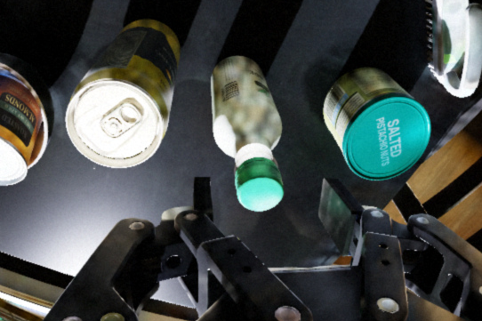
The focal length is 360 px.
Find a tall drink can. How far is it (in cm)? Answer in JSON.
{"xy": [119, 85], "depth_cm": 17.4}
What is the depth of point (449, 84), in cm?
27.7
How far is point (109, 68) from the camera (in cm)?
17.7
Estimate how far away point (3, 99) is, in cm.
24.6
